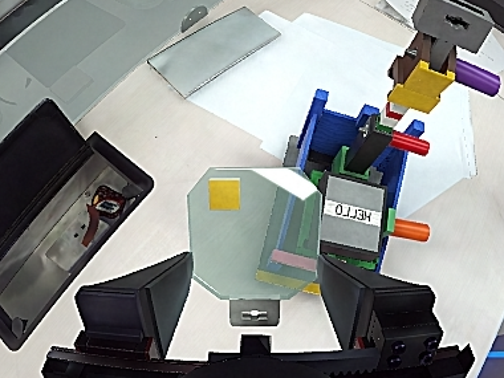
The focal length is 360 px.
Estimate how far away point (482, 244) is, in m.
0.40
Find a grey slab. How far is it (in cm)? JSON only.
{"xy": [207, 64], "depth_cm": 46.0}
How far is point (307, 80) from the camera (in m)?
0.47
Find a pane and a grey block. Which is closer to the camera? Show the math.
Pane: pixel (242, 222), depth ~ 19.2 cm
Grey block: pixel (431, 9), depth ~ 15.7 cm
Depths: 15.7 < 19.2
Answer: grey block
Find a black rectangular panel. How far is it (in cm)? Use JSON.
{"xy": [33, 169], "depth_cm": 36.7}
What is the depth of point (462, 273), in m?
0.39
